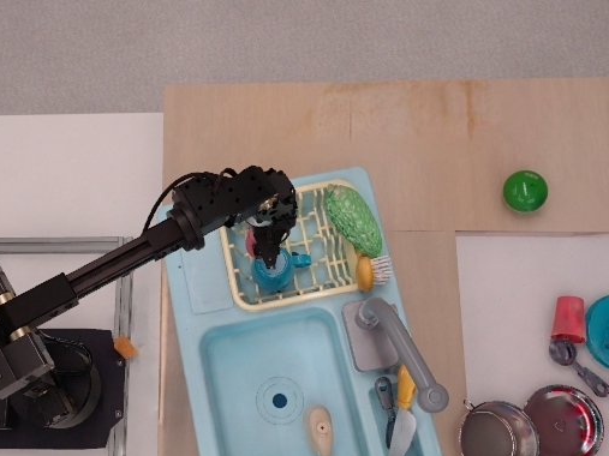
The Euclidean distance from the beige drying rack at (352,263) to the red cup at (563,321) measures 28.6 centimeters.
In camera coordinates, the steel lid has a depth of 97.1 centimeters.
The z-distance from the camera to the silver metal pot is 98.5 centimeters.
